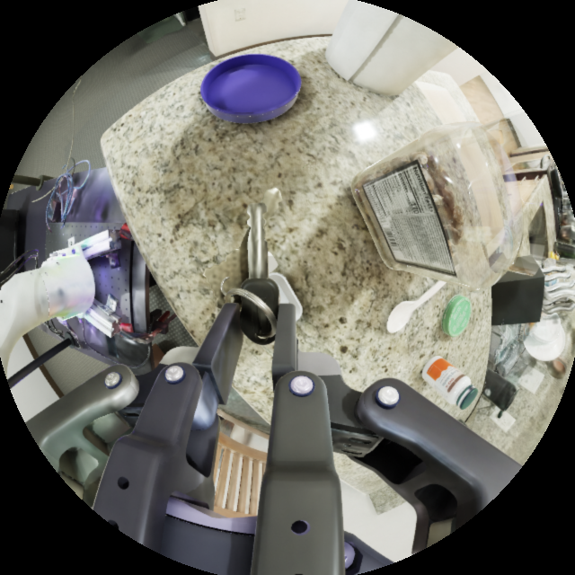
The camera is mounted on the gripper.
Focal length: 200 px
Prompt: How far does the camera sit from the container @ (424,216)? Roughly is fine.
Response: Around 5 inches.

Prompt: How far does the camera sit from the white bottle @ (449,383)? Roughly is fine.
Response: Around 8 inches.

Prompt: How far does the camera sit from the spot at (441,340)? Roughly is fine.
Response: Around 11 inches.

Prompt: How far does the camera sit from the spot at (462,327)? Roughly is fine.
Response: Around 10 inches.

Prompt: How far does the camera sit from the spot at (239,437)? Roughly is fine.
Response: Around 41 inches.

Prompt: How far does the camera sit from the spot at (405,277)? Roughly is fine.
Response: Around 9 inches.

